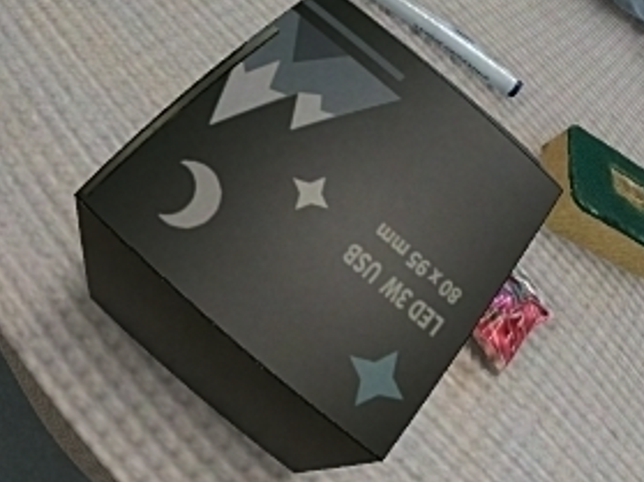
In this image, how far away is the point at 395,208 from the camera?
0.496 ft

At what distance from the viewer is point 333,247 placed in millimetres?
146

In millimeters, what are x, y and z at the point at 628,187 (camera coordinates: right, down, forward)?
(191, -36, 314)

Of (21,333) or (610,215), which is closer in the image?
(21,333)

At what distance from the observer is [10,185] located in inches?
8.51

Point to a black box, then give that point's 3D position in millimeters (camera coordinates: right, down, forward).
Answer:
[291,183], at (-8, -15, 148)

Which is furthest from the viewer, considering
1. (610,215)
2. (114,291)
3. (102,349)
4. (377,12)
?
(377,12)

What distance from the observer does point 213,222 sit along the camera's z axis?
0.14m

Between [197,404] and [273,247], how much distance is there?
0.312 ft

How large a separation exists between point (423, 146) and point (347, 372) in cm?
6.7

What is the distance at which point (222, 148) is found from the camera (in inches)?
5.78

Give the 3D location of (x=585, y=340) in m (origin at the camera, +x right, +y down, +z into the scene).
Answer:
(0.145, 0.055, 0.284)

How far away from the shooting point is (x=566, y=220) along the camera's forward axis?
29.6 centimetres

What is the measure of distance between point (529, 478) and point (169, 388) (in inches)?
6.70

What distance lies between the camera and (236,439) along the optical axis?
20.6 centimetres

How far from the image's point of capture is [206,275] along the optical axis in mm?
139

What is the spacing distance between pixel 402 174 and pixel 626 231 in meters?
0.20

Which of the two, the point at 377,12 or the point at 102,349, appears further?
the point at 377,12
